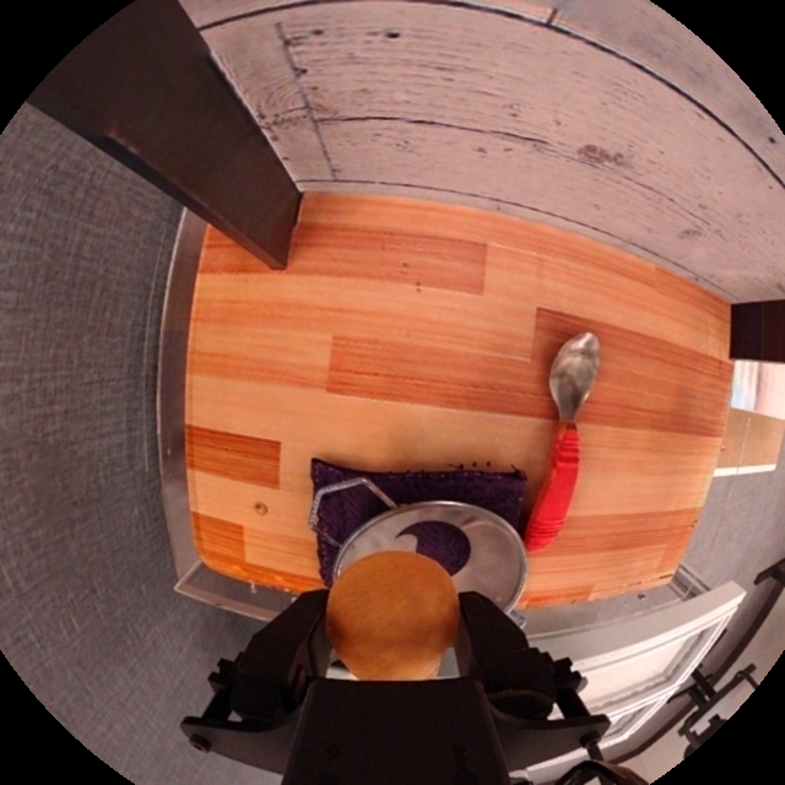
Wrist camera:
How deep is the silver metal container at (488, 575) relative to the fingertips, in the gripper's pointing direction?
5.6 cm
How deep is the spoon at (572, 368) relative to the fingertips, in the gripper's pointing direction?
5.7 cm
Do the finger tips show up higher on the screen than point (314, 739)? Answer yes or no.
yes
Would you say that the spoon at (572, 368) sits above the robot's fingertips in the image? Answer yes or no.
yes
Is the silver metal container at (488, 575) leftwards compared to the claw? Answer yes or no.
no
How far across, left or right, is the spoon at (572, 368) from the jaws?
right by 9.7 cm
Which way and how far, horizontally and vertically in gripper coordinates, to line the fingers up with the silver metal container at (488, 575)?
right by 5.3 cm and down by 1.8 cm
